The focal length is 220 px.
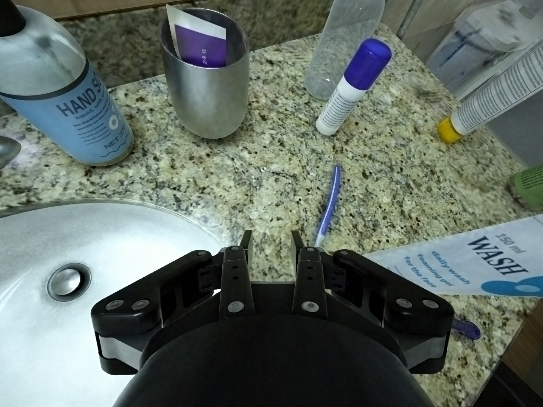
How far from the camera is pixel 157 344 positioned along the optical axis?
67 mm

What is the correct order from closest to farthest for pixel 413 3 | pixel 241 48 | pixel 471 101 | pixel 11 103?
pixel 11 103
pixel 241 48
pixel 471 101
pixel 413 3

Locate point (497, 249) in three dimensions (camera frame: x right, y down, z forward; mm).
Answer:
(114, 23, 110)

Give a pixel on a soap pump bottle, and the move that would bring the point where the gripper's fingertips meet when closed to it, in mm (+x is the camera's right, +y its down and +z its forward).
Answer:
(65,74), offset (-147, -123, -23)

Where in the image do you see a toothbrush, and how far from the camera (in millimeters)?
[328, 213], 268 millimeters

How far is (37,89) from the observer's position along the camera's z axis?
0.490 ft

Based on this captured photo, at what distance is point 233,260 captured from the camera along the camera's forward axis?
10.7 cm

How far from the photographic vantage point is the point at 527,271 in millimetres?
108

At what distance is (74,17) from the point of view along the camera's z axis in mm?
212

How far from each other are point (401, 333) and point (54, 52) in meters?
0.254

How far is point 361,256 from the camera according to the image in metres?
0.120

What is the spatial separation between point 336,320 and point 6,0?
0.246 metres

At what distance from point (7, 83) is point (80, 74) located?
4.1 centimetres

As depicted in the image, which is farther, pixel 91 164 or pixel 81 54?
pixel 91 164

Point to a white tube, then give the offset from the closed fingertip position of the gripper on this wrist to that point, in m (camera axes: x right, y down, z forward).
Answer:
(502, 93), offset (0.314, -0.181, 0.118)

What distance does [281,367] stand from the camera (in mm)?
32

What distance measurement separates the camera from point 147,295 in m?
0.087

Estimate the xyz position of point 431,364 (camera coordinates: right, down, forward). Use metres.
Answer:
(0.059, 0.060, 0.080)

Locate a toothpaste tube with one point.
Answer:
[199,34]

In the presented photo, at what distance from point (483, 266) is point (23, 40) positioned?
1.006 ft

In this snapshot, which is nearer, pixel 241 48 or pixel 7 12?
pixel 7 12
